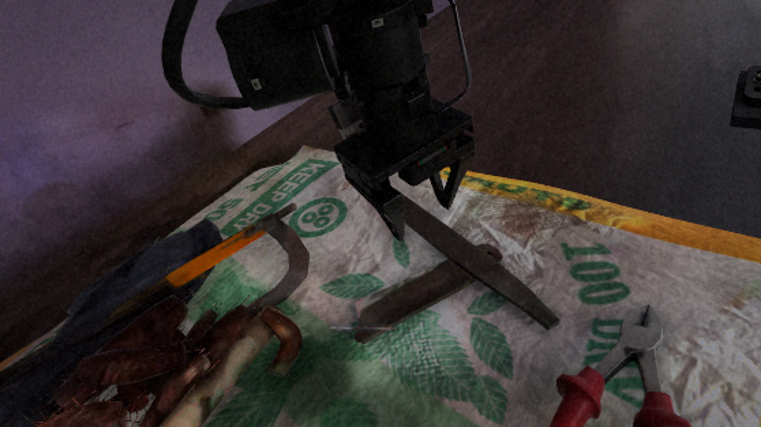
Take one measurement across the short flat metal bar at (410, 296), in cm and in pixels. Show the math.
True span ~ 9.8 cm
Opposite edges: (358, 321), (466, 271)
Apparent span = sqrt((466 - 358)**2 + (321 - 271)**2) = 119 px
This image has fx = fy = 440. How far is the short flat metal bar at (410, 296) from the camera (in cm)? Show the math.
Distance from the camera = focal length * true span / apparent span = 440 * 9.8 / 119 = 36.2 cm
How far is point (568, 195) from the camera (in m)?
0.42
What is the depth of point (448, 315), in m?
0.35
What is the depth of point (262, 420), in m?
0.31
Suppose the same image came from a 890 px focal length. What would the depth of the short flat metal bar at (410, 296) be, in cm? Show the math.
Distance from the camera = focal length * true span / apparent span = 890 * 9.8 / 119 = 73.3 cm
